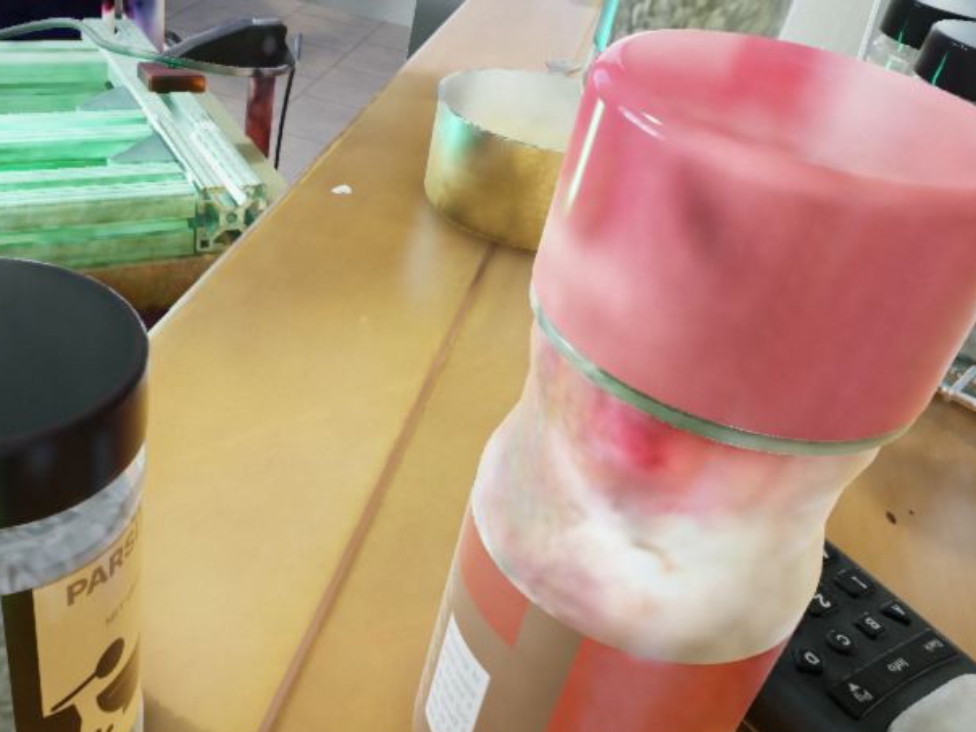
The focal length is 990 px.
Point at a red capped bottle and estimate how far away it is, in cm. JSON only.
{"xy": [581, 524], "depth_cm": 13.3}
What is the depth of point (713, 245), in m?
0.104
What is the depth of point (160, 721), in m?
0.189
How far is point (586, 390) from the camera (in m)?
0.125
